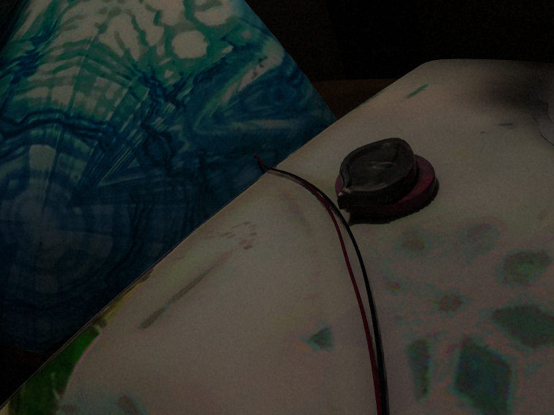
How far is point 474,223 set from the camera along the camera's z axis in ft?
0.353

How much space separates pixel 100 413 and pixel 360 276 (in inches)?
4.54

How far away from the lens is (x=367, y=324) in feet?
0.288

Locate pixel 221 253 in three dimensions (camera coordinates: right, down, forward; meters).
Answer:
(-0.027, 0.022, 0.150)

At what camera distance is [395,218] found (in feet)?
0.420

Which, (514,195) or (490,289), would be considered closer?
(490,289)

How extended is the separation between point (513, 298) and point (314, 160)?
14.6cm

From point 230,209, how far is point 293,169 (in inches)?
1.89

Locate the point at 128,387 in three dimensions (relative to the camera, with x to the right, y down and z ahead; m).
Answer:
(-0.059, 0.068, 0.098)

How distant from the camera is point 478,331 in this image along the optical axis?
0.074m

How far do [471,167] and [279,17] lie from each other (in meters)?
1.473

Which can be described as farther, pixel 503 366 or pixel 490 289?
pixel 490 289

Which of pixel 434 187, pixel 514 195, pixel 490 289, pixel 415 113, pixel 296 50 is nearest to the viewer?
pixel 490 289

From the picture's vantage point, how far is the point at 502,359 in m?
0.063

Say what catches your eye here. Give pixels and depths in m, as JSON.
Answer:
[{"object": "pink disc", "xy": [424, 167], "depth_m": 0.138}]

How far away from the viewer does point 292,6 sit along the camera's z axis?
1.332 meters

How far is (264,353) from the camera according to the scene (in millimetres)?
96

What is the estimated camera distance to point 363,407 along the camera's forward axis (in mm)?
70
